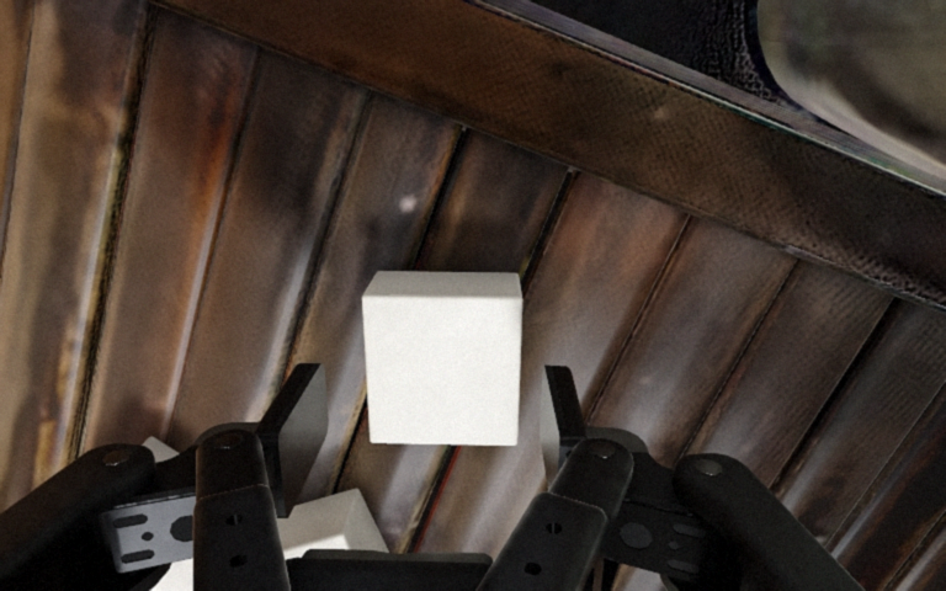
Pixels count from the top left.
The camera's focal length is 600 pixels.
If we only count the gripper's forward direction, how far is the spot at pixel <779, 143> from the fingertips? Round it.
Estimated 3 cm.
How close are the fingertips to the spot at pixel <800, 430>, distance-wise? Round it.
approx 14 cm
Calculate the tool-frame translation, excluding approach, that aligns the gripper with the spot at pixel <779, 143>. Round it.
Move 10 cm right and 6 cm up.
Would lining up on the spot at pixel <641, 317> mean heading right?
Yes.
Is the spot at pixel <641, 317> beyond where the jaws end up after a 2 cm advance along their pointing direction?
Yes.
